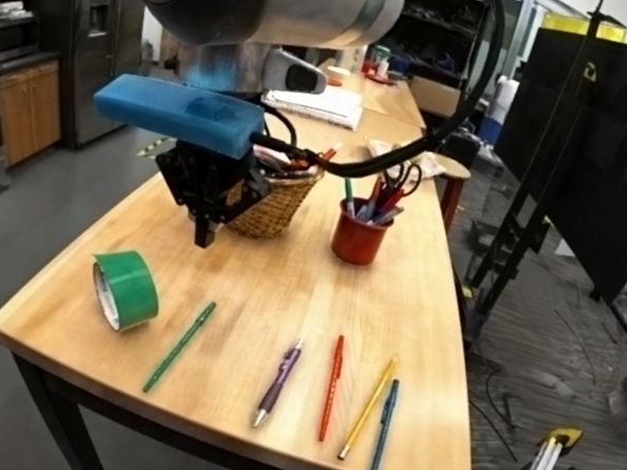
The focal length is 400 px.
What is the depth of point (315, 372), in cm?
45.4
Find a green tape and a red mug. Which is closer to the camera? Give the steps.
Green tape: pixel (113, 271), depth ≈ 39.9 cm
Red mug: pixel (349, 241), depth ≈ 60.8 cm
Compare the depths: 39.9 < 60.8
Answer: green tape
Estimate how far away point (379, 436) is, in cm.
39.4
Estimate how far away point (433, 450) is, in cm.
39.3
